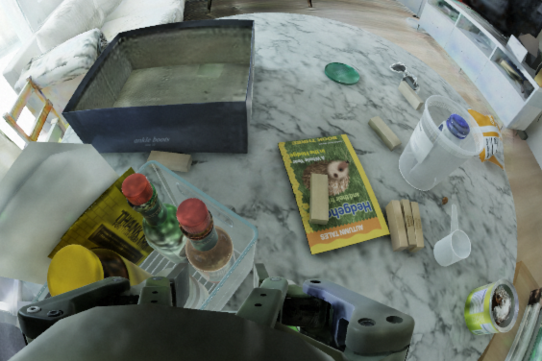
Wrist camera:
jaw alignment to the paperback book located at 355,214 = right 18.5 cm / up 2.8 cm
the block located at 399,241 separation from fingertips = 29.3 cm
lateral and vertical fingertip move to point 208,175 = left 3.8 cm / up 8.9 cm
the paperback book located at 355,214 depth along approach from the gripper tips = 20.4 cm
